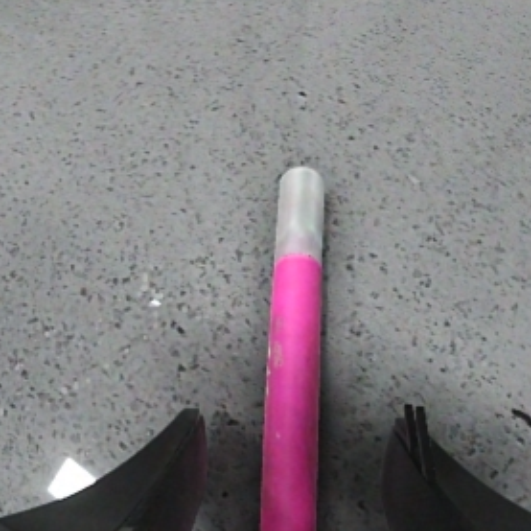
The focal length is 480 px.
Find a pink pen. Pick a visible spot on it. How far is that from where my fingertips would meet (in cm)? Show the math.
Where the fingertips would meet: at (295, 437), depth: about 12.5 cm
Pink pen: at (280, 528), depth: about 11.7 cm
Forward = object depth - fingertip depth = 11.7 - 12.5 = -0.8 cm
Right of the fingertips: about -0.4 cm
Down from the fingertips: about 2.3 cm
Distance = sqrt(forward^2 + right^2 + down^2) = sqrt((-0.8)^2 + (-0.4)^2 + 2.3^2) = 2.5 cm
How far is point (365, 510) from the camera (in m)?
0.134
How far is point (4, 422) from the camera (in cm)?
13.1
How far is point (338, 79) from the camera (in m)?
0.191
